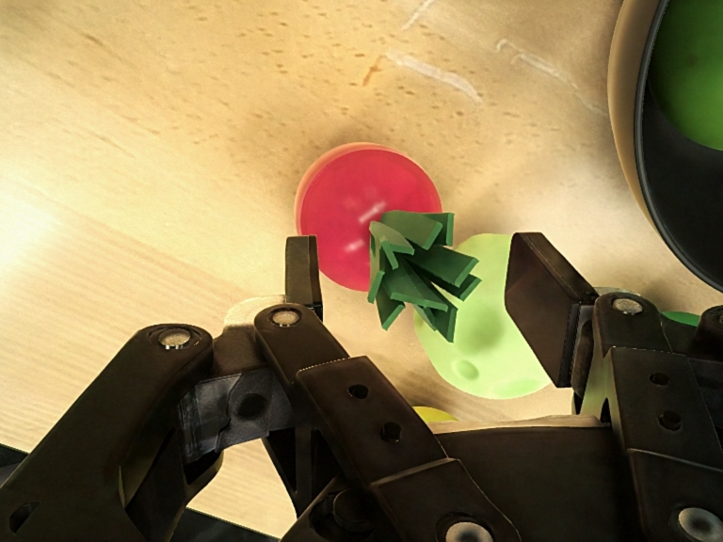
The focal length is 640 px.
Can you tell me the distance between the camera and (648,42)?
0.595 feet

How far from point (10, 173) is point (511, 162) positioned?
193 millimetres

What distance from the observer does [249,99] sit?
0.782 ft

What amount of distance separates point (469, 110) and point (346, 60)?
5.2cm

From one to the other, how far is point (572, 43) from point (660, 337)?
16.7 cm

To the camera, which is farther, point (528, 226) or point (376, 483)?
point (528, 226)

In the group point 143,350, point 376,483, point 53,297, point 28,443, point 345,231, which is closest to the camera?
point 376,483

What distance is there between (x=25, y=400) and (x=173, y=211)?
113 mm

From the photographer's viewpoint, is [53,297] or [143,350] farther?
[53,297]

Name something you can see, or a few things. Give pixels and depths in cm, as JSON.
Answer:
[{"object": "red radish", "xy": [348, 214], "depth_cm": 20.3}]

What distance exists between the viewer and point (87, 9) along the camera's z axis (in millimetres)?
219

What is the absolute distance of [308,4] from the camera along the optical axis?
0.227m

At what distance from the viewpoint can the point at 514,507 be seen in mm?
79

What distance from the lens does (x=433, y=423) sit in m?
0.093

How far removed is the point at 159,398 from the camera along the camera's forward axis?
9.3 centimetres

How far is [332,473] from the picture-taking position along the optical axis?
9.6cm

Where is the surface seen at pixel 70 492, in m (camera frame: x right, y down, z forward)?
(-0.035, 0.026, 0.076)

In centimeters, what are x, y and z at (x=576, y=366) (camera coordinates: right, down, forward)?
(4.2, 1.9, 12.7)
